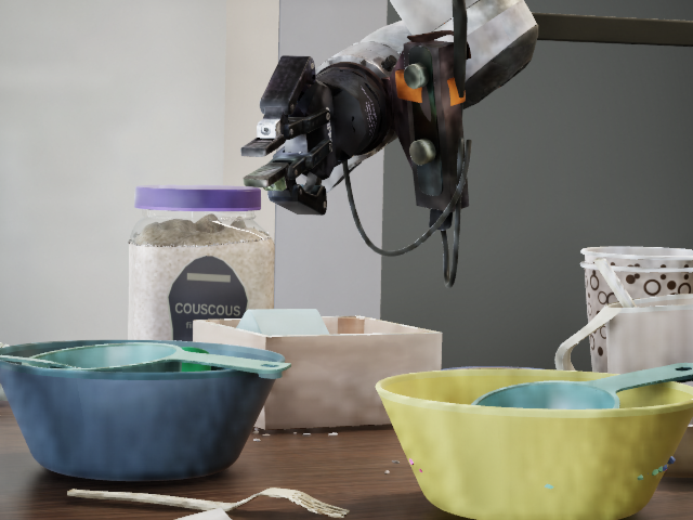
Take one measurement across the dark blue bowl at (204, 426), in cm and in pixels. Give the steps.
Real size ≈ 13.7 cm
Opposite edges: (15, 419), (253, 426)
Size in pixels = √((253 - 15)² + (426 - 419)²) = 238 px
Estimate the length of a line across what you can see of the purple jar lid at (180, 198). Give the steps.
Real size ≈ 9.3 cm
Opposite edges: (134, 198), (260, 198)
Size in pixels = 260 - 134 = 126 px
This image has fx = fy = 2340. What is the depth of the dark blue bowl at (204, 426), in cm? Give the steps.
Distance = focal length · real size / size in pixels = 2340 · 13.7 / 238 = 134.7 cm
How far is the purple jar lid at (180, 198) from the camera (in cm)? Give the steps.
Distance = focal length · real size / size in pixels = 2340 · 9.3 / 126 = 172.7 cm
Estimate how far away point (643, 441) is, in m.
1.205
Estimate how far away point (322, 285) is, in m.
3.332
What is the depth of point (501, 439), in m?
1.191
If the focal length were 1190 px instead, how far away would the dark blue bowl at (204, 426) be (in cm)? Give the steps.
Distance = focal length · real size / size in pixels = 1190 · 13.7 / 238 = 68.5 cm
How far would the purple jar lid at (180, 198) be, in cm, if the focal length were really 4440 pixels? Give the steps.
Distance = focal length · real size / size in pixels = 4440 · 9.3 / 126 = 327.7 cm
